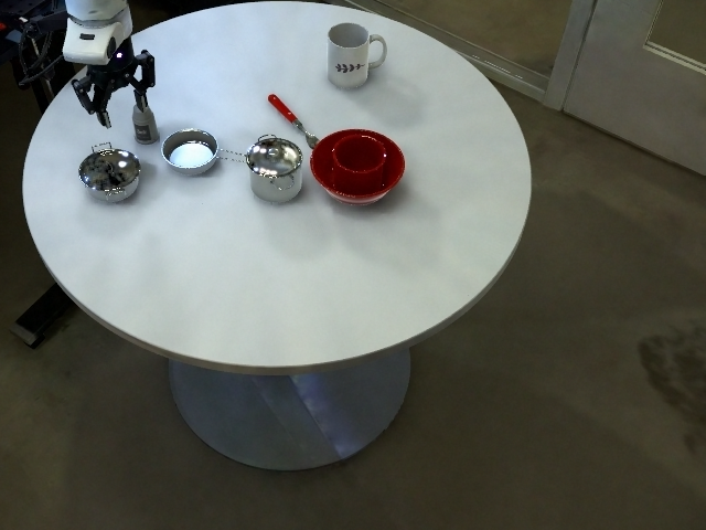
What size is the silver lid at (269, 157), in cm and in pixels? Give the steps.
Real span ≈ 9.4 cm
Opposite edges: (246, 157), (301, 157)
Span in pixels = 301 - 246 = 55 px
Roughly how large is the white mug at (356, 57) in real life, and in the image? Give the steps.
Real span ≈ 12.0 cm
Opposite edges: (356, 23), (356, 87)
Span in pixels = 87 - 23 = 64 px
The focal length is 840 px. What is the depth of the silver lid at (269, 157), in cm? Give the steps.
Distance from the camera = focal length · real span / span in pixels = 840 · 9.4 / 55 = 143.6 cm
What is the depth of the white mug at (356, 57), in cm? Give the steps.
Distance from the camera = focal length · real span / span in pixels = 840 · 12.0 / 64 = 157.5 cm
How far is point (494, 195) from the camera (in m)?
1.481
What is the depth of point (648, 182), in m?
2.547
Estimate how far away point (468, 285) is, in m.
1.357
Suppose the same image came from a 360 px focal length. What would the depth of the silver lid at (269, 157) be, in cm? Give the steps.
Distance from the camera = focal length · real span / span in pixels = 360 · 9.4 / 55 = 61.5 cm
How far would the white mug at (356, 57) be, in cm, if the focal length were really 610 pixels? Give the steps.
Distance from the camera = focal length · real span / span in pixels = 610 · 12.0 / 64 = 114.4 cm
